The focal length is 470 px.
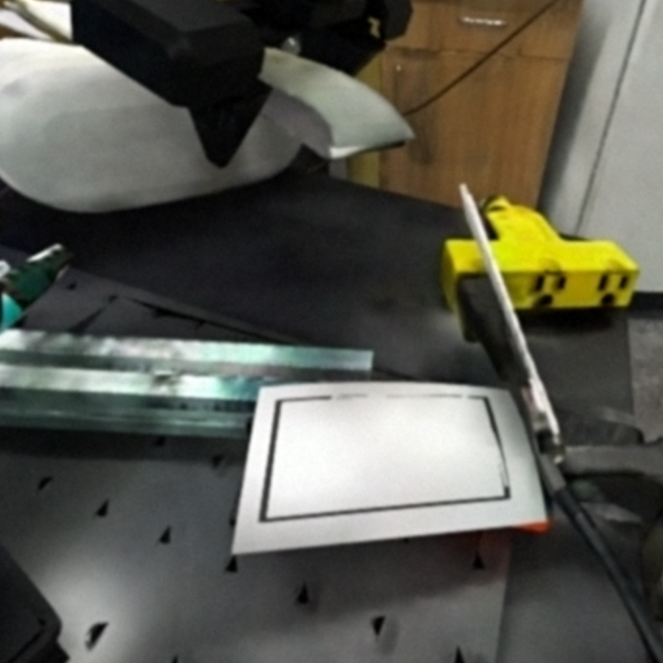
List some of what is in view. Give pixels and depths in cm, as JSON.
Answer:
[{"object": "white vr headset", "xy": [69, 136], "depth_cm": 27.2}]

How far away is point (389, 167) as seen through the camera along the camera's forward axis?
1.172 metres

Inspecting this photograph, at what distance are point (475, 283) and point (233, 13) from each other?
161 mm

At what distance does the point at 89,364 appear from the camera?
0.738 ft

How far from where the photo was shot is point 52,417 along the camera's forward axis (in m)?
0.224

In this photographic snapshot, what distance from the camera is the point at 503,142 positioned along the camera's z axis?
1.061 meters

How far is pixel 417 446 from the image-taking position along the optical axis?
0.572 feet

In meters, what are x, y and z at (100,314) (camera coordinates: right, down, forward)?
(-0.105, -0.020, 0.275)

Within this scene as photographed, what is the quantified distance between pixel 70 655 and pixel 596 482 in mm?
161

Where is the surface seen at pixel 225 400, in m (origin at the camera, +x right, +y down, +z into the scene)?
(-0.032, 0.016, 0.200)

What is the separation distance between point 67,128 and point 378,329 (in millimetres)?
198

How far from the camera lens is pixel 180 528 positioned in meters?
0.205

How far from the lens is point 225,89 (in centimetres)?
18.0

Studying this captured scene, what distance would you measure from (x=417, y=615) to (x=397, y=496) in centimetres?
3.7

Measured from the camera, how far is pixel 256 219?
33.7 centimetres
